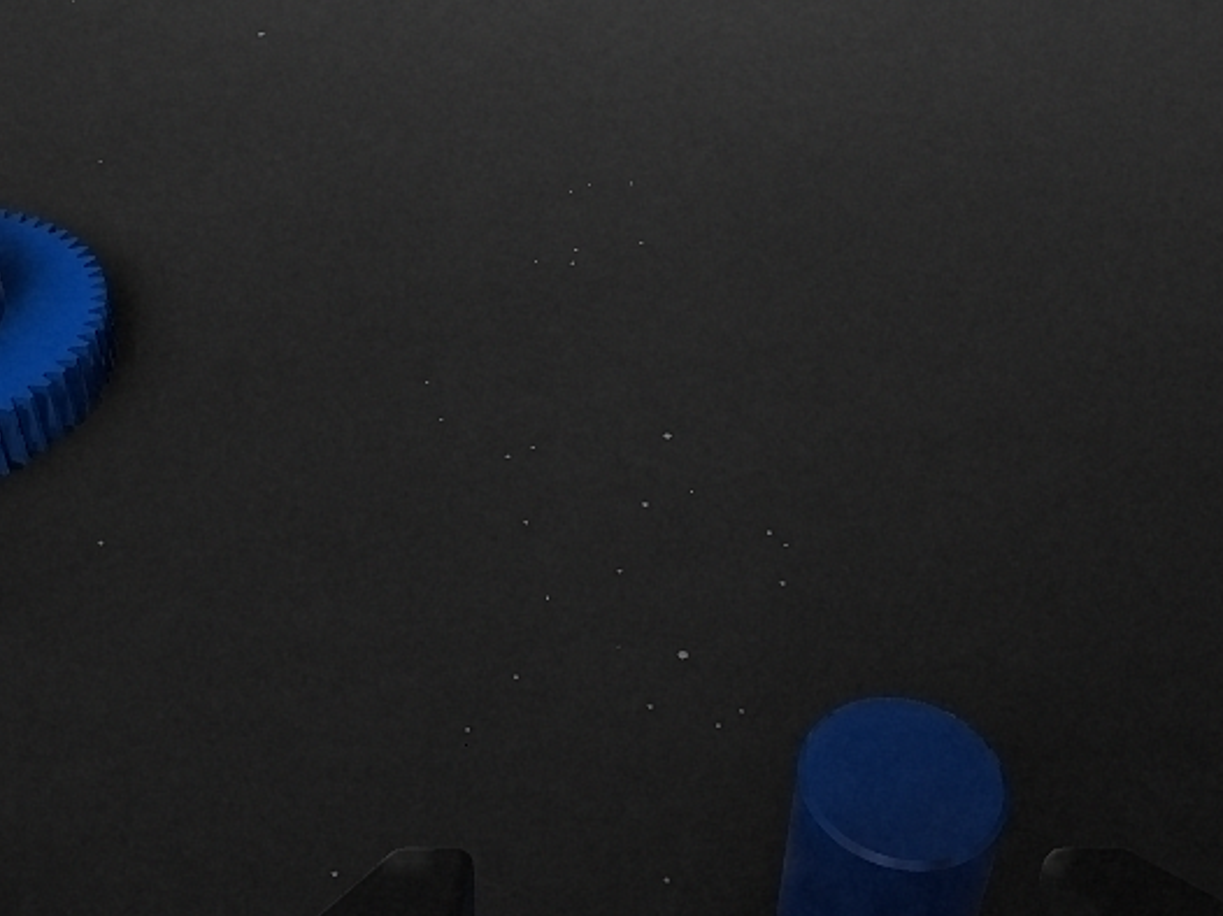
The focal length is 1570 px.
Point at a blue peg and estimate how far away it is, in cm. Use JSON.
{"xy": [921, 849], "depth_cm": 11.6}
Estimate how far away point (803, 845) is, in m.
0.123
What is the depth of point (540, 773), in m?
0.181
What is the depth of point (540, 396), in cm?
23.4
